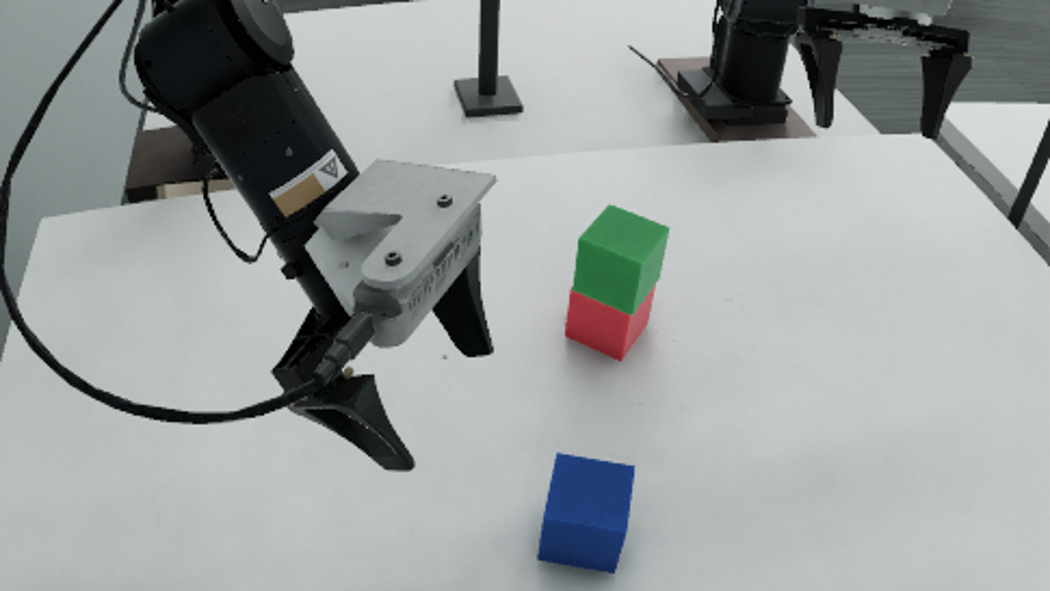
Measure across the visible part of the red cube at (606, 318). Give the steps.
Real size: about 6.5 cm
Opposite edges: (567, 314), (647, 324)
Apparent size = sqrt((647 - 567)^2 + (324 - 314)^2) = 81 px
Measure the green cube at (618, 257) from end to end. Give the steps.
Real size: about 7.0 cm
Opposite edges: (601, 302), (636, 214)
Apparent size = sqrt((636 - 601)^2 + (302 - 214)^2) = 95 px
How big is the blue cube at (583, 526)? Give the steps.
Real size: about 6.9 cm
Opposite edges: (577, 566), (596, 459)
Apparent size = sqrt((596 - 577)^2 + (566 - 459)^2) = 109 px
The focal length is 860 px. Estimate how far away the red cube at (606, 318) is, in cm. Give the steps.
Depth = focal length * real size / apparent size = 860 * 6.5 / 81 = 69.0 cm
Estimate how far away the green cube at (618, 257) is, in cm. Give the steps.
Depth = focal length * real size / apparent size = 860 * 7.0 / 95 = 63.4 cm
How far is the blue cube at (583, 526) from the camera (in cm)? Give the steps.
Depth = focal length * real size / apparent size = 860 * 6.9 / 109 = 54.4 cm
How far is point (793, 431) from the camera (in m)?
0.602
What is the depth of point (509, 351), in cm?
65.6
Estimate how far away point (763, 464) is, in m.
0.581
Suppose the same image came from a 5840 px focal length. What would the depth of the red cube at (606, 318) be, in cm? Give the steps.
Depth = focal length * real size / apparent size = 5840 * 6.5 / 81 = 468.6 cm
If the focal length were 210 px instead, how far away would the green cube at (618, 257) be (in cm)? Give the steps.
Depth = focal length * real size / apparent size = 210 * 7.0 / 95 = 15.5 cm
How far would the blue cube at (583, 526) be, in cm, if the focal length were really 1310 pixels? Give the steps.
Depth = focal length * real size / apparent size = 1310 * 6.9 / 109 = 82.9 cm
